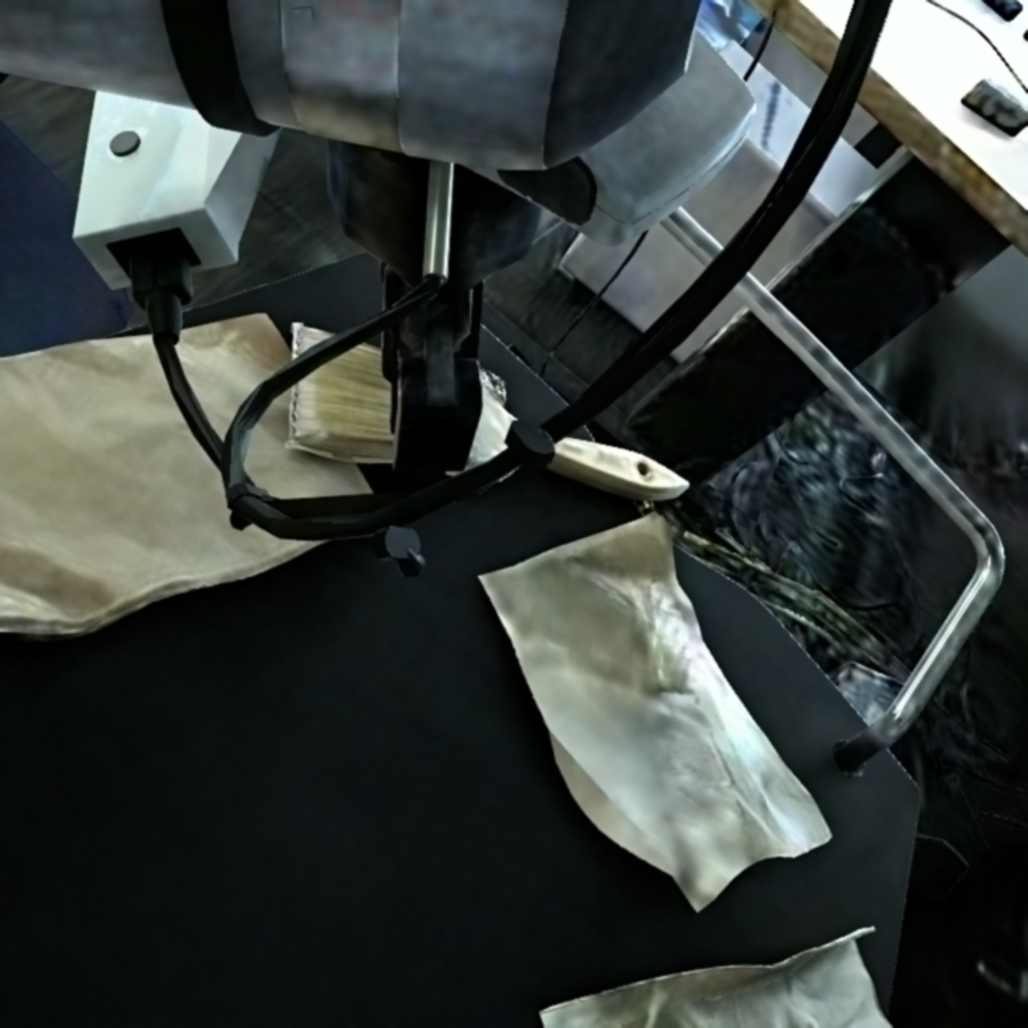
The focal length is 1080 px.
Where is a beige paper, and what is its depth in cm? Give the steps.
Location: (668, 747)
Edges: (560, 546), (734, 876)
Size in the image = sqrt((734 - 560)^2 + (876 - 546)^2) = 373 px
Real size ≈ 15.3 cm
Distance = focal length * real size / size in the image = 1080 * 15.3 / 373 = 44.3 cm
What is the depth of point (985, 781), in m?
1.687
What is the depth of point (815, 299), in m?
1.420
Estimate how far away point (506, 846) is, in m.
0.394
